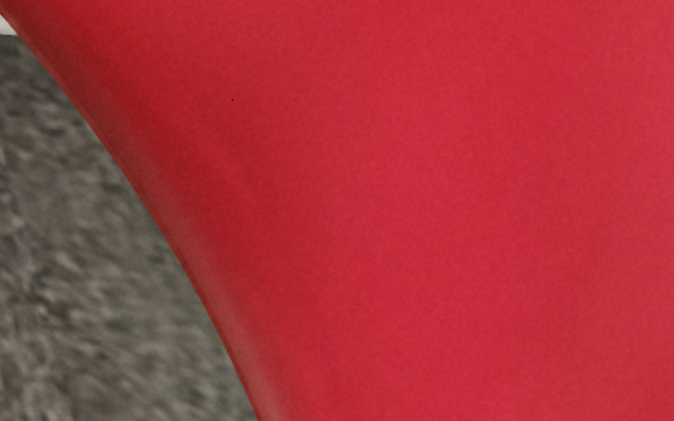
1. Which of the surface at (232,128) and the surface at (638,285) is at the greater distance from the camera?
Checking the surface at (232,128) against the surface at (638,285), the farther from the camera turns out to be the surface at (232,128).
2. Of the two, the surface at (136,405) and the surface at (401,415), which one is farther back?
Of the surface at (136,405) and the surface at (401,415), the one farther from the camera is the surface at (136,405).
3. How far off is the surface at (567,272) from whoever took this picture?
The camera sees the surface at (567,272) at a depth of 663 millimetres.
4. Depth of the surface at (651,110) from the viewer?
The surface at (651,110) lies at roughly 649 millimetres from the camera.
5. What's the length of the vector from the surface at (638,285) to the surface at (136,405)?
From the surface at (638,285) to the surface at (136,405) it is 899 millimetres.
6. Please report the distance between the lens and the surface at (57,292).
From the viewpoint of this photo, the surface at (57,292) is 1544 millimetres away.
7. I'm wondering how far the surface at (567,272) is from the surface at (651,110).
Straight-line distance, the surface at (651,110) to the surface at (567,272): 39 millimetres.
